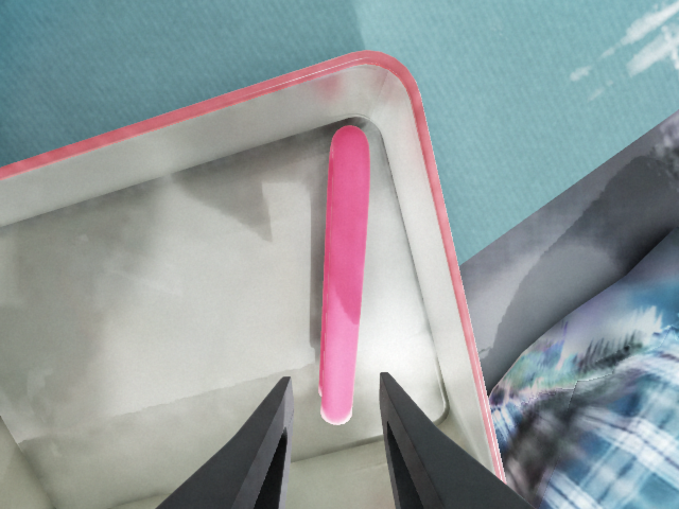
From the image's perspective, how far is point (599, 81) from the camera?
13.2cm

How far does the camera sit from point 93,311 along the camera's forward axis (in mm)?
152

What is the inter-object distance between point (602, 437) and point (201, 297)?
7.50 inches

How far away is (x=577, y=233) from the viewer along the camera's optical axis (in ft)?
0.486

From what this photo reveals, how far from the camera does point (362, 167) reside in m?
0.107

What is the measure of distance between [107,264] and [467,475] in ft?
0.570

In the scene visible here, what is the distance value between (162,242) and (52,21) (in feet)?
0.346

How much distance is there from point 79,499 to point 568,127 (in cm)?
33.9

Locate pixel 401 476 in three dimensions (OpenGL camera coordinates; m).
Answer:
(0.017, -0.062, -0.080)

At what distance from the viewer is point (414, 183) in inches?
4.08

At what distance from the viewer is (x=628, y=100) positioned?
0.133m

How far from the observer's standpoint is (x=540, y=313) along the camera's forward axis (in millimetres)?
153

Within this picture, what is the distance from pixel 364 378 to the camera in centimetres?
15.9

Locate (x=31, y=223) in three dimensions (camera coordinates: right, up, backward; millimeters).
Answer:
(-153, 15, -143)

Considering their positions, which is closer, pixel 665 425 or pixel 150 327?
pixel 665 425

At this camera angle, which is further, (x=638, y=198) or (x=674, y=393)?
(x=638, y=198)
